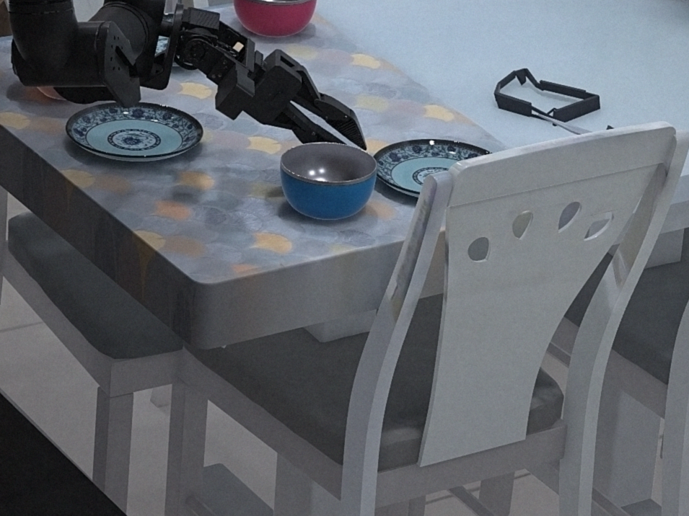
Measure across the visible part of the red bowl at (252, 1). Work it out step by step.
Physical size ~ 11.8 cm
Edges: (233, 4), (315, 4)
Size in the image = 315 - 233 = 82 px
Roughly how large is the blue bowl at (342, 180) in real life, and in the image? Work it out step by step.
Physical size ~ 11.8 cm
Edges: (280, 181), (374, 181)
Size in the image = 374 - 280 = 94 px
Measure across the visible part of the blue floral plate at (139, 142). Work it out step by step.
Physical size ~ 18.0 cm
Edges: (65, 131), (203, 131)
Size in the image = 203 - 65 = 138 px
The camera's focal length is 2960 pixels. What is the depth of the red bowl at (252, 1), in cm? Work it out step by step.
Depth = focal length * physical size / size in the image = 2960 * 11.8 / 82 = 426.0 cm
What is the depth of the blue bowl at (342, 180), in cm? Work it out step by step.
Depth = focal length * physical size / size in the image = 2960 * 11.8 / 94 = 371.6 cm
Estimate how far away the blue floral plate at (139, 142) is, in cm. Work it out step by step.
Depth = focal length * physical size / size in the image = 2960 * 18.0 / 138 = 386.1 cm
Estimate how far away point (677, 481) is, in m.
4.125
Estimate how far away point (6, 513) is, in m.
3.899
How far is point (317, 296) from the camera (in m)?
3.644
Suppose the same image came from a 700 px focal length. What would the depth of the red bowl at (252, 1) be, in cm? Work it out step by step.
Depth = focal length * physical size / size in the image = 700 * 11.8 / 82 = 100.7 cm
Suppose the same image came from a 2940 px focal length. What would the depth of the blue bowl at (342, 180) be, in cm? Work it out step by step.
Depth = focal length * physical size / size in the image = 2940 * 11.8 / 94 = 369.1 cm
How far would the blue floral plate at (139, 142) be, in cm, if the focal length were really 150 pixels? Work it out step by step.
Depth = focal length * physical size / size in the image = 150 * 18.0 / 138 = 19.6 cm
